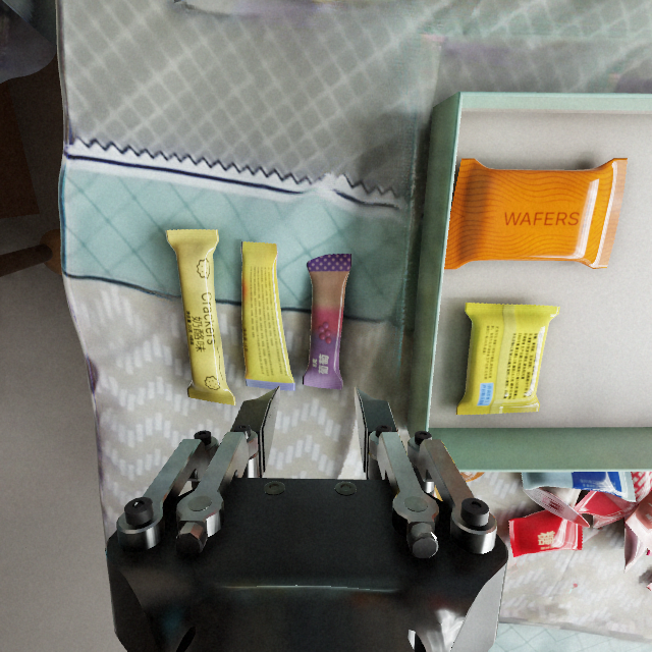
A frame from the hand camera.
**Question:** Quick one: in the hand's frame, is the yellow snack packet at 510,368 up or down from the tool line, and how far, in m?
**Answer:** 0.016 m down

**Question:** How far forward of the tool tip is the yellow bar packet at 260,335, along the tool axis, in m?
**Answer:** 0.081 m

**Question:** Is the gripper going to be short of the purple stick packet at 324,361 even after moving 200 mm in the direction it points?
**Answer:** no

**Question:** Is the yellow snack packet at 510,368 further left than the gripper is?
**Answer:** no

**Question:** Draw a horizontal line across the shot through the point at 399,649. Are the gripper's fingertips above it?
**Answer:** yes

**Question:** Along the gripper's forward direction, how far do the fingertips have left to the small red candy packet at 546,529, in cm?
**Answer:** 9.6 cm

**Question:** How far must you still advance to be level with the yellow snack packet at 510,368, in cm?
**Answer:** 7.6 cm

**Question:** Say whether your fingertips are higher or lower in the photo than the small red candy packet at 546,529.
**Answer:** higher

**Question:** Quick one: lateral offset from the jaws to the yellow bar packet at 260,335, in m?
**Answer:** 0.040 m to the left

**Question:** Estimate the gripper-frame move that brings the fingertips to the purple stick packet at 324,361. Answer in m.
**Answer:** 0.003 m to the right; 0.014 m down; 0.084 m forward

